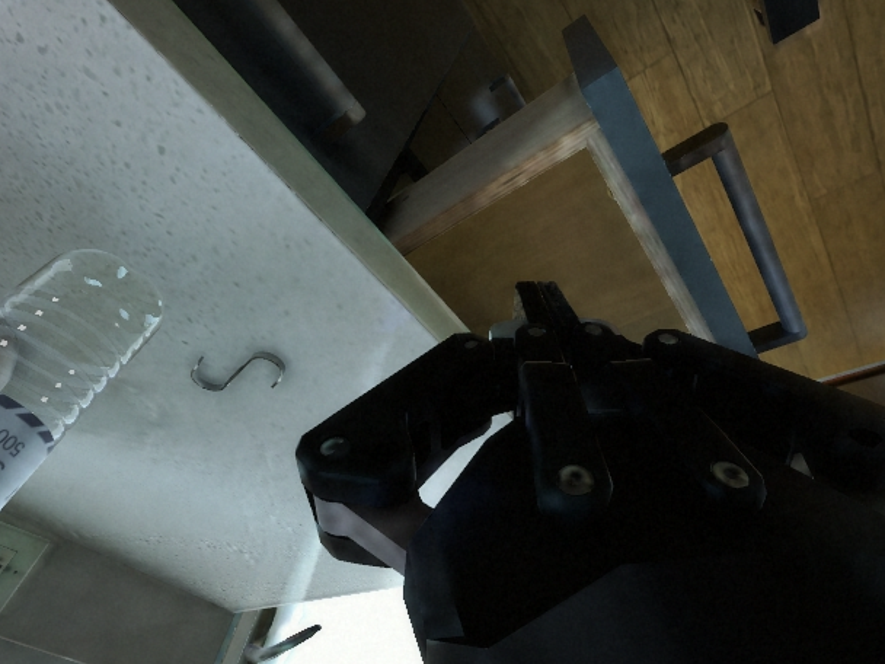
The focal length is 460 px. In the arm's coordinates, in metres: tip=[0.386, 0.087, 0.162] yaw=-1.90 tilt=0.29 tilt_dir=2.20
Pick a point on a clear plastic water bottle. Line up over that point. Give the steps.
Clear plastic water bottle: at (3, 363)
Where the gripper would land: (533, 169)
Error right in the picture ≈ -0.215 m
Error up in the picture ≈ -0.031 m
Picture right, in the arm's axes = (cos(yaw), sin(yaw)) = (cos(-1.90), sin(-1.90)) = (-0.323, -0.946)
Picture up, in the arm's axes = (-sin(yaw), cos(yaw)) = (0.946, -0.323)
Move = error right · picture right + error up · picture up = -0.215 · (-0.323, -0.946) + (-0.031) · (0.946, -0.323) = (0.040, 0.213) m
Target = tip + move = (0.386, 0.087) + (0.040, 0.213) = (0.426, 0.300) m
Length of the move = √(0.040² + 0.213²) = 0.217 m
Lined up to begin with (within 0.02 m)? 0.217 ≥ 0.02, so no
